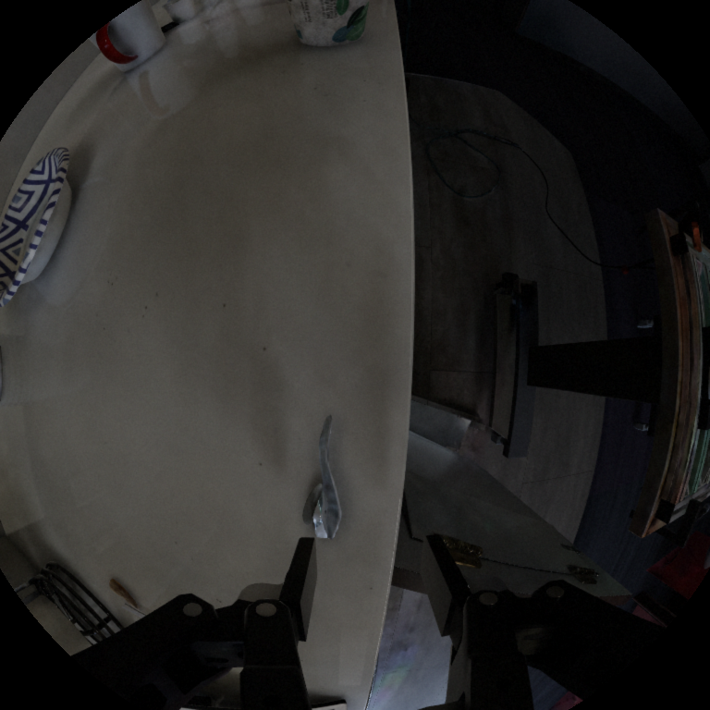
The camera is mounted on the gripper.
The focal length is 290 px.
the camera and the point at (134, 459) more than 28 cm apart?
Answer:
no
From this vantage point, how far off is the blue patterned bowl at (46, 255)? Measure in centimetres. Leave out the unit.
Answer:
12.8
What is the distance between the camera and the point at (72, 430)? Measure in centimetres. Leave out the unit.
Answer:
13.2
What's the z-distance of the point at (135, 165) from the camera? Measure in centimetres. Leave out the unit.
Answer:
13.7
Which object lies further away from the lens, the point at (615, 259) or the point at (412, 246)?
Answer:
point at (615, 259)
